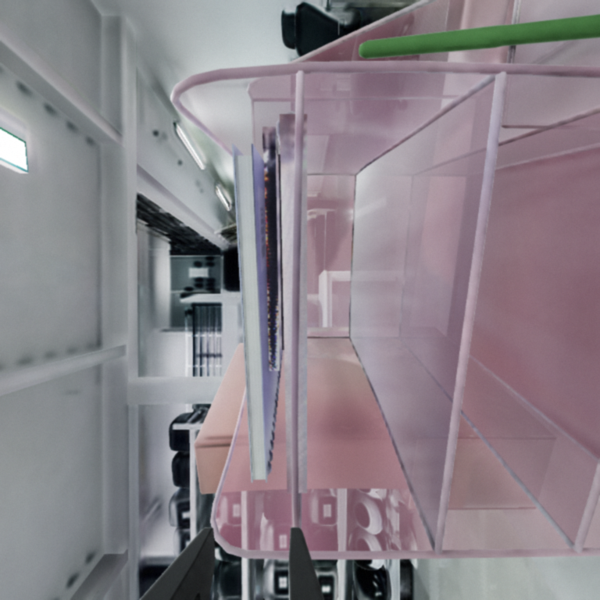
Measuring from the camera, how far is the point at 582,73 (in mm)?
115

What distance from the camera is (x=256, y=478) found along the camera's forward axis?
0.606ft

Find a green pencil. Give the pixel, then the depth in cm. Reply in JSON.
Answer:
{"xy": [484, 37], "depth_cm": 17.8}

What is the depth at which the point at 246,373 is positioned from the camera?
0.166m

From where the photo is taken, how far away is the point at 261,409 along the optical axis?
173mm

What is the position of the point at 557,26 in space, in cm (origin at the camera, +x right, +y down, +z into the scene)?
(13.0, -13.8, 16.0)

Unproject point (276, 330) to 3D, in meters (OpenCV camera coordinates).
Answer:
(-0.015, 0.019, 0.201)

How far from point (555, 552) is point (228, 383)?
32.1cm

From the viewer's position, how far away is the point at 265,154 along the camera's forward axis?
0.184 meters

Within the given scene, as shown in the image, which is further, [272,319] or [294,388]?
[272,319]

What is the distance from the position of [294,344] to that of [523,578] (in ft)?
6.492

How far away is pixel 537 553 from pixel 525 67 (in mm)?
232

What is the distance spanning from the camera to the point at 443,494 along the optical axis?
6.27 inches

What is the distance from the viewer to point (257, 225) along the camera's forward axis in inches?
5.89

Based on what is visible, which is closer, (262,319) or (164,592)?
(164,592)

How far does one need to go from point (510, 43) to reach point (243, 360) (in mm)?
414

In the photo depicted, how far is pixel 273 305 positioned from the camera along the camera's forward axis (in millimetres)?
199

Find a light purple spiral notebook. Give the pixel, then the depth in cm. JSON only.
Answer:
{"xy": [251, 236], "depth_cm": 14.8}

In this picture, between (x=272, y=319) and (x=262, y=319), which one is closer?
(x=262, y=319)
